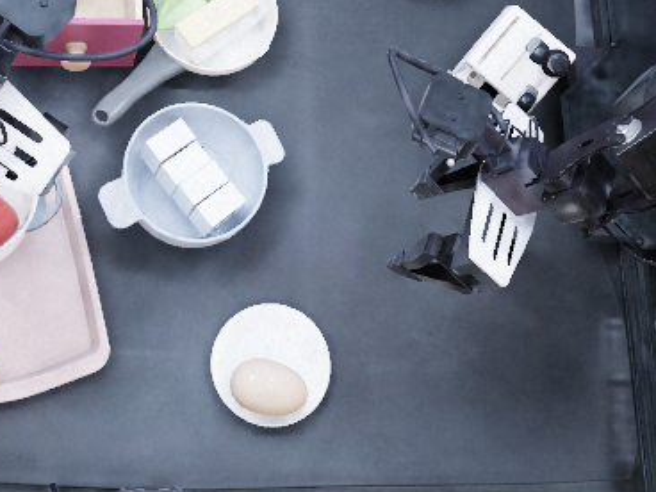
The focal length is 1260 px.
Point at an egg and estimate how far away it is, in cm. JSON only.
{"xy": [286, 389], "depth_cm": 98.7}
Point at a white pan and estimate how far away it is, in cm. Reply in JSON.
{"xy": [122, 98], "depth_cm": 105.5}
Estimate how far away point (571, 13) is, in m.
1.239
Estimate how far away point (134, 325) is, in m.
1.022
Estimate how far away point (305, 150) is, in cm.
111.7
